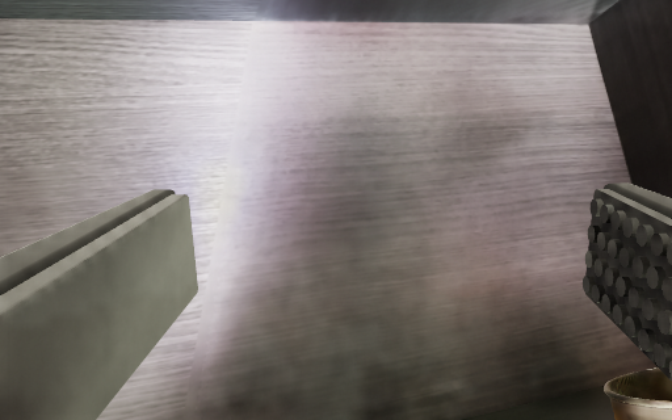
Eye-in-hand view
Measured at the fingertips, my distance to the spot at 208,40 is three hundred twenty-nine millimetres.
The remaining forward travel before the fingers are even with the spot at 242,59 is two hundred ninety-nine millimetres.
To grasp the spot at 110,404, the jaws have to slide left.
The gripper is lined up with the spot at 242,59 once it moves one hundred two millimetres left and forty-three millimetres up.
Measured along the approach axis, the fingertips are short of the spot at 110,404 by one hundred sixty-four millimetres.
